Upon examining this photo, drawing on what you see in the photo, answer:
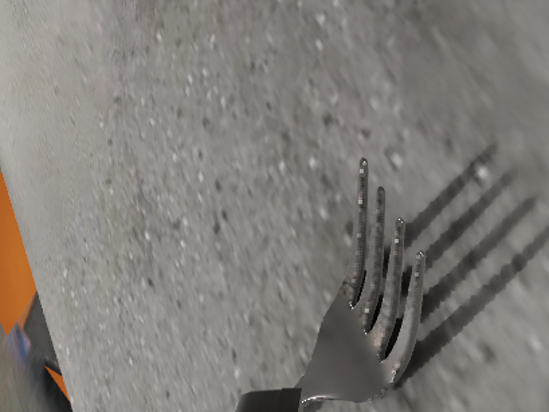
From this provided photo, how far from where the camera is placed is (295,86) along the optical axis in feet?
0.53

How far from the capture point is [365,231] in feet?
0.39

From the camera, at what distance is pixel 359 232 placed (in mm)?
120

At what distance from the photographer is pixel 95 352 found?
0.866ft

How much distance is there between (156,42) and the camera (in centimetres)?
22.1

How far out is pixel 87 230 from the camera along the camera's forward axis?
0.27m

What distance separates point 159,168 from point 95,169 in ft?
0.17

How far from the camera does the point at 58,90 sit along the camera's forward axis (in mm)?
295

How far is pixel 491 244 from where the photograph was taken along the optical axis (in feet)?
0.37

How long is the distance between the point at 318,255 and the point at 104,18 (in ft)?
0.48

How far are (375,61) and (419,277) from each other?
58 mm

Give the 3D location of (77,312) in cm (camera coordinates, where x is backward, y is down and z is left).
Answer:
(-27.9, 4.2, 7.6)

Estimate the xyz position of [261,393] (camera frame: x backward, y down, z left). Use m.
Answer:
(-0.076, 0.021, 0.001)

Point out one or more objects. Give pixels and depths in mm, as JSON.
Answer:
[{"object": "fork", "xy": [360, 356], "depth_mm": 138}]
